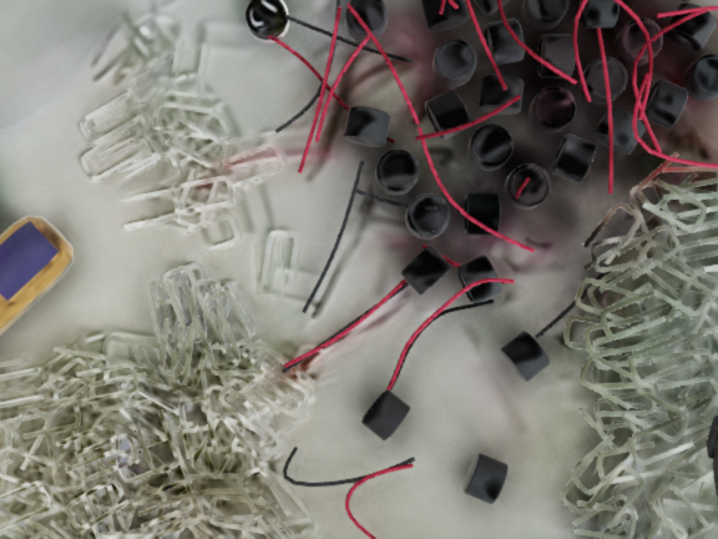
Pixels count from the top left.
From the viewpoint of this photo, the surface at [617, 363] is 30.0cm away.
The estimated depth of the black buzzer @ [520, 349] from the camera is 30.4cm.
The surface at [687, 96] has a depth from the camera of 31.0cm.
In camera coordinates, the surface at [253, 9] has a depth of 31.2cm.
